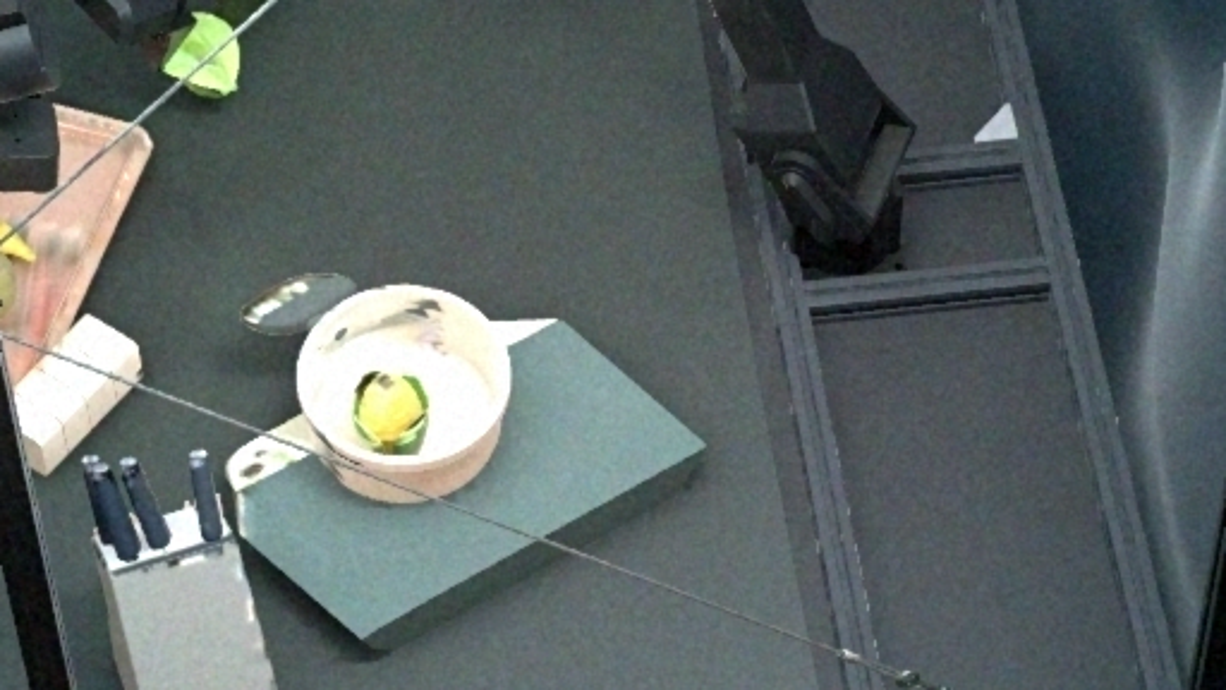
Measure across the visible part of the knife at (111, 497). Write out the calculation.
Actual span ≈ 6.1 cm
Edge pixels: (99, 462), (133, 562)
Span in the image = √((133 − 99)² + (562 − 462)²) = 106 px
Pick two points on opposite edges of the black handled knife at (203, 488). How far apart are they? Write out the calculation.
Actual span ≈ 5.2 cm
Edge pixels: (197, 450), (213, 540)
Span in the image = √((213 − 197)² + (540 − 450)²) = 91 px
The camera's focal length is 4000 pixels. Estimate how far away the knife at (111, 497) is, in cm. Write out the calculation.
Distance = focal length × actual span / span in the image = 4000 × 6.1 / 106 = 230.2 cm
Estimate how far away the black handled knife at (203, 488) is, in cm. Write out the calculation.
Distance = focal length × actual span / span in the image = 4000 × 5.2 / 91 = 228.6 cm
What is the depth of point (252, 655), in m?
2.21
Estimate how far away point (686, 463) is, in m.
2.34
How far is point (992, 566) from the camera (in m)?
2.34
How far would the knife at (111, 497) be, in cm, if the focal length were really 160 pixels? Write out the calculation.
Distance = focal length × actual span / span in the image = 160 × 6.1 / 106 = 9.2 cm
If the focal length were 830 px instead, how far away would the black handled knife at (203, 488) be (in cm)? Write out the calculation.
Distance = focal length × actual span / span in the image = 830 × 5.2 / 91 = 47.4 cm
